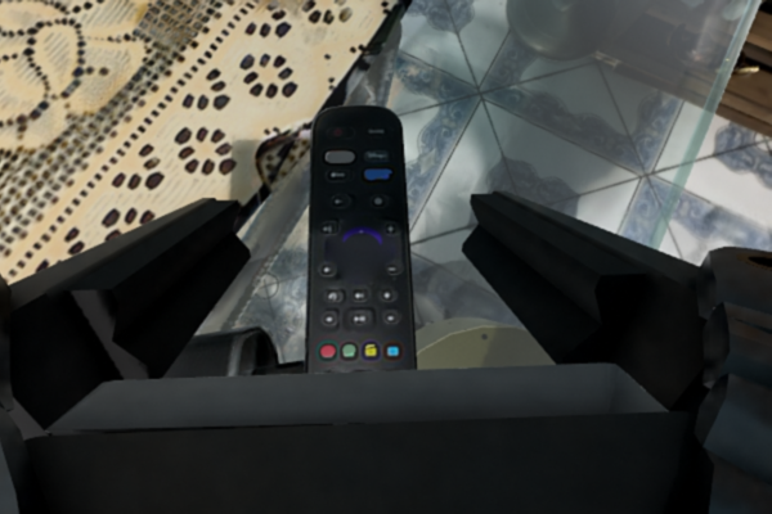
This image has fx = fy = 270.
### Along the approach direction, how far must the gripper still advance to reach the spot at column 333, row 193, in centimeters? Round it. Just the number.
3

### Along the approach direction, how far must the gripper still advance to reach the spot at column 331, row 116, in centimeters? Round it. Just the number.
5

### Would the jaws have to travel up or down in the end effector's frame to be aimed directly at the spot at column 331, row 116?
up

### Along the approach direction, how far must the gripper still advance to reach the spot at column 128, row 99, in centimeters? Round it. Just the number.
8

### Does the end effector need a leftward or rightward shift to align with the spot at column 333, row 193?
left

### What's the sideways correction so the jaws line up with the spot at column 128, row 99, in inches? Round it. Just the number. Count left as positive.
5

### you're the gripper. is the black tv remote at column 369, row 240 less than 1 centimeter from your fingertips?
no

